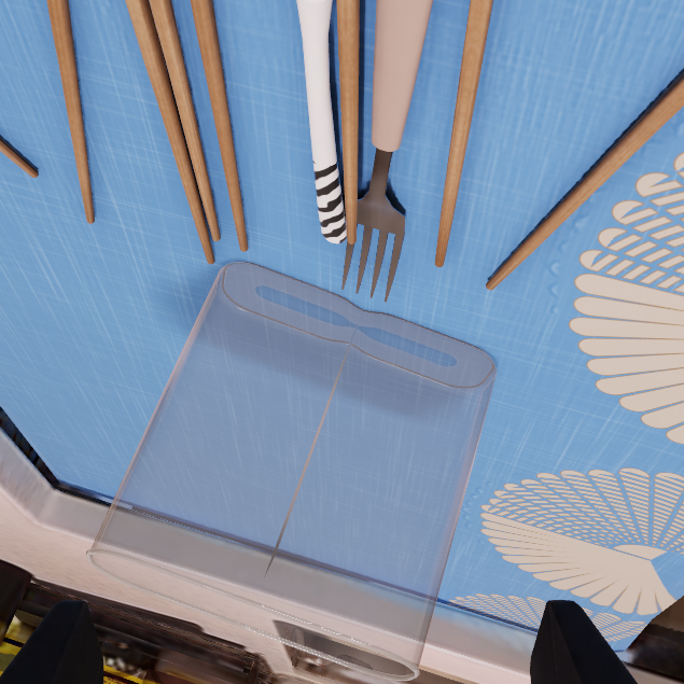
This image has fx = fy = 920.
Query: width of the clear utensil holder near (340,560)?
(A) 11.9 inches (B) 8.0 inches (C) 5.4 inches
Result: (C)
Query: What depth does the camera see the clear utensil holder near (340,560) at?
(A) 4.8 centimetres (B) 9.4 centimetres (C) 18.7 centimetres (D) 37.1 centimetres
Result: (D)
